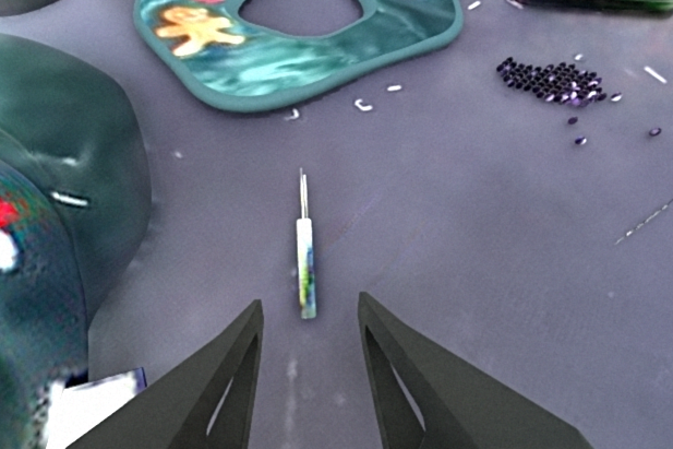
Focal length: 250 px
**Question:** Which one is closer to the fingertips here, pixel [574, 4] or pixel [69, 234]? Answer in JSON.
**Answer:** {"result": "pixel [69, 234]"}

